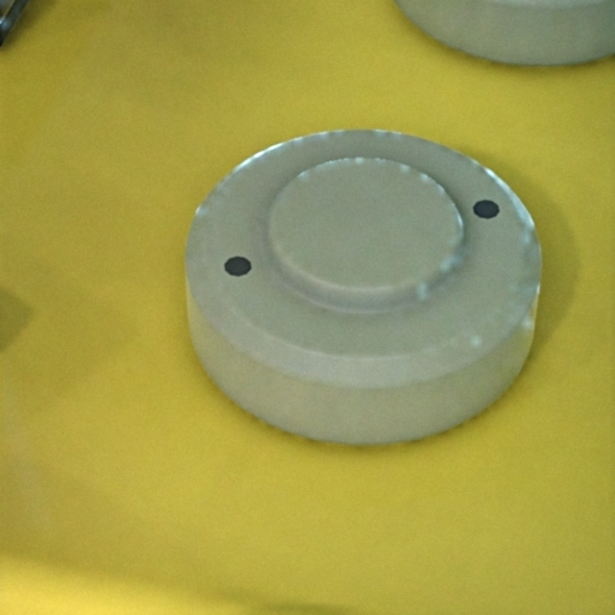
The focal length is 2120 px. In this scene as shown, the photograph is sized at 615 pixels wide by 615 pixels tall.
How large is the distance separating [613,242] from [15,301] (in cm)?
16.4

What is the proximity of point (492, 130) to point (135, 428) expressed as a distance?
148 mm

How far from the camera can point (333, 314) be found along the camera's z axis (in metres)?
0.53

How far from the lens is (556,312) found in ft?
1.86

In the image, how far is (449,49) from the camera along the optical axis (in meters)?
0.64

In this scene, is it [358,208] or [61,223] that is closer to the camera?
[358,208]

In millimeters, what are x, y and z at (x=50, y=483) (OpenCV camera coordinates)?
(-64, 44, 527)

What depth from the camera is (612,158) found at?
0.61m

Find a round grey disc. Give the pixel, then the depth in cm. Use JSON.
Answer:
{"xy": [307, 331], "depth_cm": 52.2}

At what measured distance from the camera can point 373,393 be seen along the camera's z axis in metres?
0.52

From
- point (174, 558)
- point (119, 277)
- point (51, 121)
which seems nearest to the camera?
point (174, 558)

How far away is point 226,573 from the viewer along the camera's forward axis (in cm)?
50.9

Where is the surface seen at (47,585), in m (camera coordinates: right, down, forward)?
(-0.062, 0.066, 0.506)

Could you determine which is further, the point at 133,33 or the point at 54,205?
the point at 133,33

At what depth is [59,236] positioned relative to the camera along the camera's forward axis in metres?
0.58

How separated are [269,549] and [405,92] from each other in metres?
0.17

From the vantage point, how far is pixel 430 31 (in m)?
0.64

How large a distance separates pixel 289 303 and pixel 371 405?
33 millimetres
